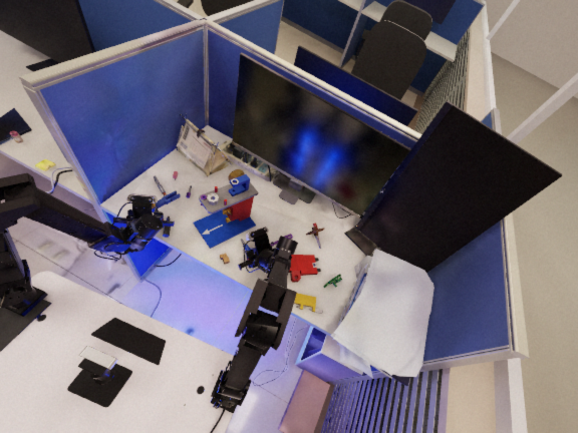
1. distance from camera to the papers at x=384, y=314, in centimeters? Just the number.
86.6
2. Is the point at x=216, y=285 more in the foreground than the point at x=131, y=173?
no
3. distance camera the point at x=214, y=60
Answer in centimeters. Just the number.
108.7
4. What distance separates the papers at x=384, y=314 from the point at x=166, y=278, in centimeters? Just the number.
128.5
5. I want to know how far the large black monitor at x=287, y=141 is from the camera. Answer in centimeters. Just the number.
98.8
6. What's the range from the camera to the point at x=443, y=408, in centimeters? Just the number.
68.0
